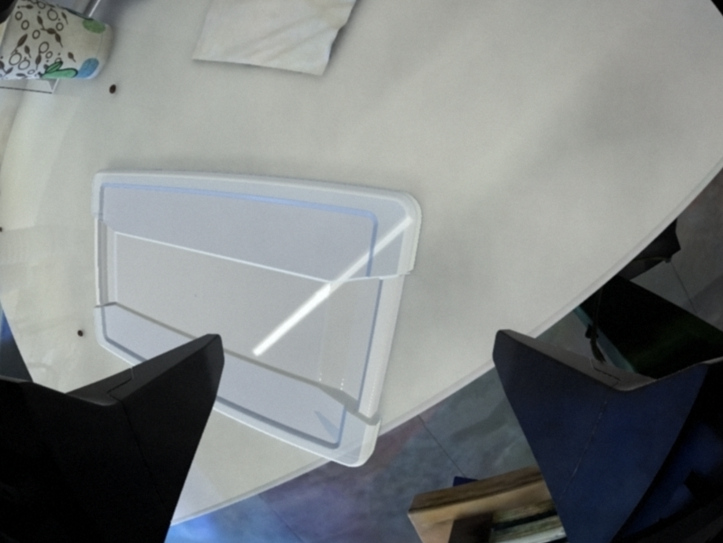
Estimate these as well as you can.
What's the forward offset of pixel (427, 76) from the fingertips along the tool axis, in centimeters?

8.9 centimeters

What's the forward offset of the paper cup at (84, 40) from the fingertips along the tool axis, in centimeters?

17.6 centimeters

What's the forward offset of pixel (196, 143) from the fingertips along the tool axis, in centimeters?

14.6 centimeters

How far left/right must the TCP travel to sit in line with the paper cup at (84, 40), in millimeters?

left by 224 millimeters

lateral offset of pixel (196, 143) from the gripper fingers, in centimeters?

left by 10.1 centimeters

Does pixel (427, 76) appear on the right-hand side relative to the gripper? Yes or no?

yes

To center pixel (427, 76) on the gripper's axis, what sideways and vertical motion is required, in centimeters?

right by 3.9 centimeters, up by 10.2 centimeters

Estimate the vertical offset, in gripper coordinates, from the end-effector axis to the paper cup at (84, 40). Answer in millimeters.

up by 185 millimeters

